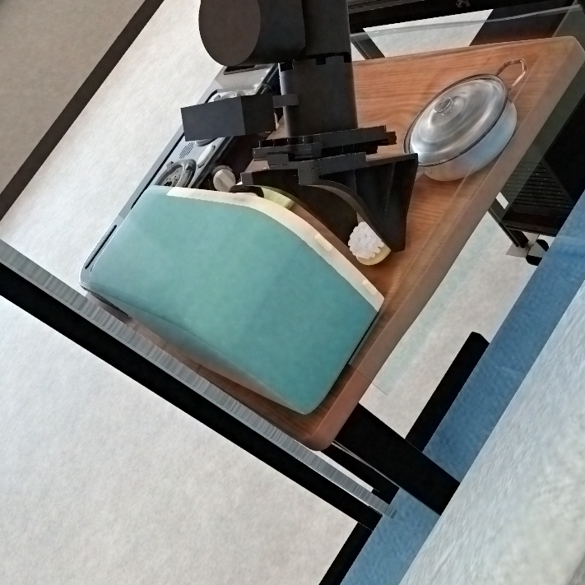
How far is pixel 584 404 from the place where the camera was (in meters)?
0.30

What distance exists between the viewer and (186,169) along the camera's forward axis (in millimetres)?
911

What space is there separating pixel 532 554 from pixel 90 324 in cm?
45.2

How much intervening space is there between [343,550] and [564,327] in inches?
44.14

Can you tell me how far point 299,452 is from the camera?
54.0cm

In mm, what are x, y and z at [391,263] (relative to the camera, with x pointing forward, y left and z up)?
(617, -83, 24)

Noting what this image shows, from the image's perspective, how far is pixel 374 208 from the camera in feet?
1.90

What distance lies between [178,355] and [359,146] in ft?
1.00

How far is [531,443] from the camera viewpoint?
1.053ft

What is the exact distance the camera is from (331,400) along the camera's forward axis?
1.867 feet

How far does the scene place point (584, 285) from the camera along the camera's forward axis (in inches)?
15.41

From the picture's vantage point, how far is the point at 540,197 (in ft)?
4.20

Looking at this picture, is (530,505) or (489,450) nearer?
(530,505)

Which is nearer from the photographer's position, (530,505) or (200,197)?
(530,505)

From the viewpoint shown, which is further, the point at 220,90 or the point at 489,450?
the point at 220,90

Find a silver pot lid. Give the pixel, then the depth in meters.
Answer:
(458, 131), 0.597 meters

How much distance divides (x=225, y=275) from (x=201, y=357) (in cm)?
14.8

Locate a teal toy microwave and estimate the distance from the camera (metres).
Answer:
[249, 318], 0.497 metres

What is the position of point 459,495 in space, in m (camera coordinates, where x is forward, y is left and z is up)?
(0.364, -0.084, -0.102)
